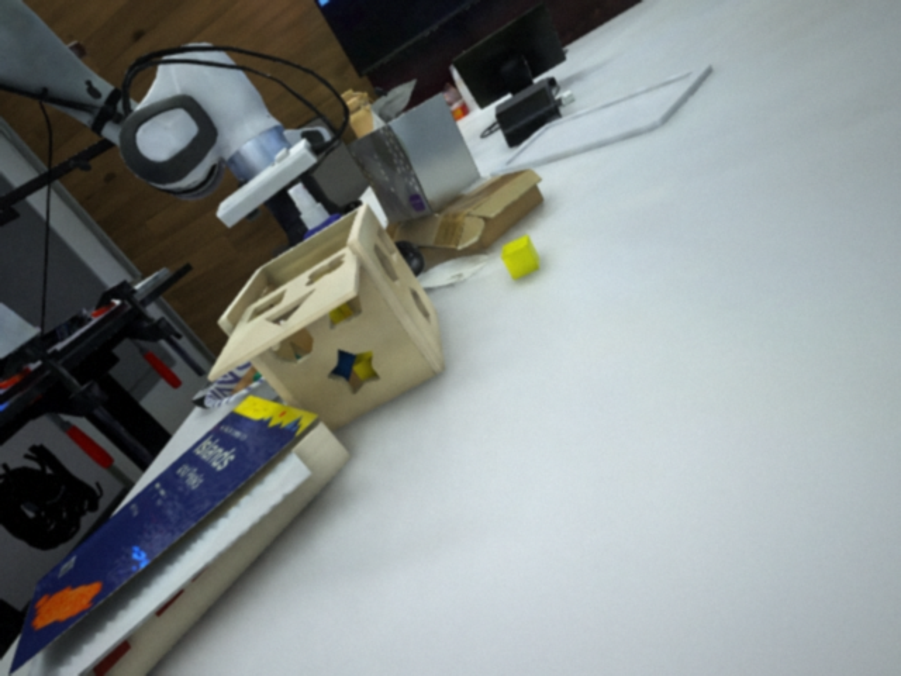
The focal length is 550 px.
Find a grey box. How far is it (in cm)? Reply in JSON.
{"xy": [414, 180], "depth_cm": 73.8}
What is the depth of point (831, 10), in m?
0.753
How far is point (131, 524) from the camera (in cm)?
46.1
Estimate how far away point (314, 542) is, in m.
0.392
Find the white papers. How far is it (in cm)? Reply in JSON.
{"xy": [159, 583], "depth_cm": 36.8}
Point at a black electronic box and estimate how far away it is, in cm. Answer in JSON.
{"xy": [528, 110], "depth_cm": 107.3}
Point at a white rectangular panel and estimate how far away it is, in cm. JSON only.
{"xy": [559, 144], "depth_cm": 91.4}
